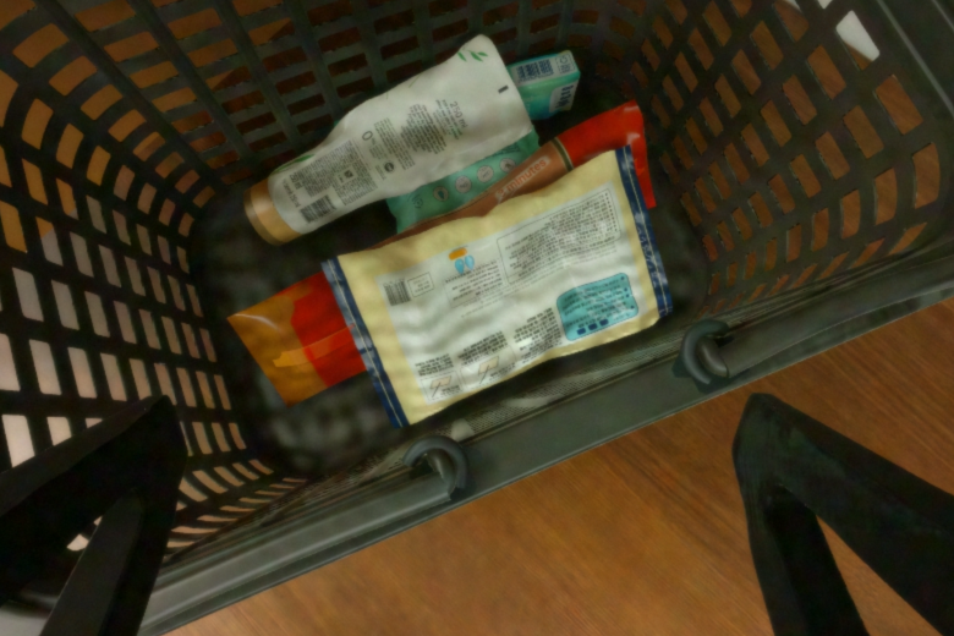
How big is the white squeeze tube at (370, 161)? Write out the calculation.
Physical size ≈ 20.6 cm
Endpoints: (255, 229), (512, 79)
Size in the image = √((512 - 255)² + (229 - 79)²) = 298 px
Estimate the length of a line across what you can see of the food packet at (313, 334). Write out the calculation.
Physical size ≈ 6.2 cm
Endpoints: (258, 363), (344, 319)
Size in the image = √((344 - 258)² + (363 - 319)²) = 97 px
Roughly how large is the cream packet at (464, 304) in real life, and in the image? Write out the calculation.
Physical size ≈ 21.5 cm
Endpoints: (357, 346), (654, 232)
Size in the image = √((654 - 357)² + (346 - 232)²) = 318 px
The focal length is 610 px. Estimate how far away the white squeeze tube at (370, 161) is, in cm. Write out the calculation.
Depth = focal length · physical size / size in the image = 610 · 20.6 / 298 = 42.2 cm
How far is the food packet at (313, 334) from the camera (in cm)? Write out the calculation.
Depth = focal length · physical size / size in the image = 610 · 6.2 / 97 = 39.0 cm
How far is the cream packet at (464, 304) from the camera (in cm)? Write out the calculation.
Depth = focal length · physical size / size in the image = 610 · 21.5 / 318 = 41.2 cm
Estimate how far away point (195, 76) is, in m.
0.360
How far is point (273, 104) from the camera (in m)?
0.406
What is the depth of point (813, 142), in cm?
31.8
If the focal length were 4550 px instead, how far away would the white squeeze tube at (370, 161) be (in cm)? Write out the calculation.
Depth = focal length · physical size / size in the image = 4550 · 20.6 / 298 = 314.5 cm
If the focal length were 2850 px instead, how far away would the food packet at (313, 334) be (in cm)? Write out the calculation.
Depth = focal length · physical size / size in the image = 2850 · 6.2 / 97 = 182.2 cm
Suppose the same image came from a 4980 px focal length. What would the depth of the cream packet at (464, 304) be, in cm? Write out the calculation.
Depth = focal length · physical size / size in the image = 4980 · 21.5 / 318 = 336.7 cm
